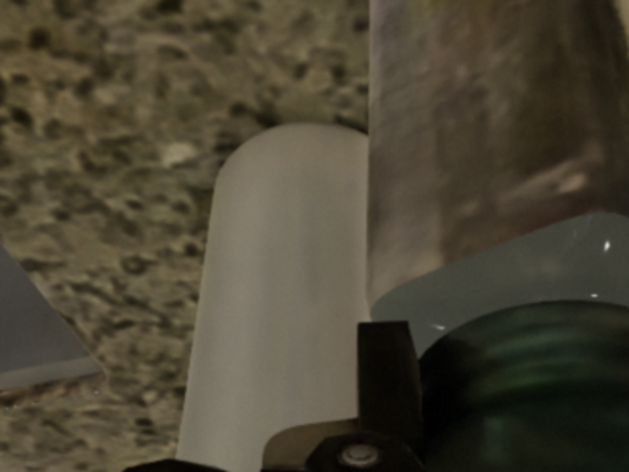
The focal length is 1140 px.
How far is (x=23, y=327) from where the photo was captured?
49.8 cm

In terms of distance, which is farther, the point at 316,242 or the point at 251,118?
the point at 251,118

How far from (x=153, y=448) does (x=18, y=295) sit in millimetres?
92

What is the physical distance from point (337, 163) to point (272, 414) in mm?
93

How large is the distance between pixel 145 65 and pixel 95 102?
0.074ft

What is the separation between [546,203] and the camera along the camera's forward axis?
16.1 centimetres

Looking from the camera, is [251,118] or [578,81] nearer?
[578,81]

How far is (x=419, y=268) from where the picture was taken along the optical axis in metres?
0.17

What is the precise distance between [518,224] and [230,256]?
6.63 inches

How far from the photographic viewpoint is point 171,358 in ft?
1.47

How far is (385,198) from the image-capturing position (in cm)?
18.3

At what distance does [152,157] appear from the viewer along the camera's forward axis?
14.55 inches

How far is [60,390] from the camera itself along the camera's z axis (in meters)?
0.48

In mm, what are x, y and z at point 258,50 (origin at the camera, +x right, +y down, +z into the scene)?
(-16, -54, 336)

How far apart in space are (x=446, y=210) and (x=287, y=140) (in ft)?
0.58

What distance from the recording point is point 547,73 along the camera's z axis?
0.18 m

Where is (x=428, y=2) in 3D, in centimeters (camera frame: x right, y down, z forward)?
(2.1, -4.2, 20.6)

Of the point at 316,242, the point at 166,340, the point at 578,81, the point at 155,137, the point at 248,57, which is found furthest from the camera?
the point at 166,340

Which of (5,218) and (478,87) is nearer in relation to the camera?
(478,87)

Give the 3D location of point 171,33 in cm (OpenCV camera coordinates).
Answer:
(-4.1, -5.9, 33.3)

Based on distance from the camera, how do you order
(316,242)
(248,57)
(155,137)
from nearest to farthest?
(316,242) < (248,57) < (155,137)

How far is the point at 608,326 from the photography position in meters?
0.15
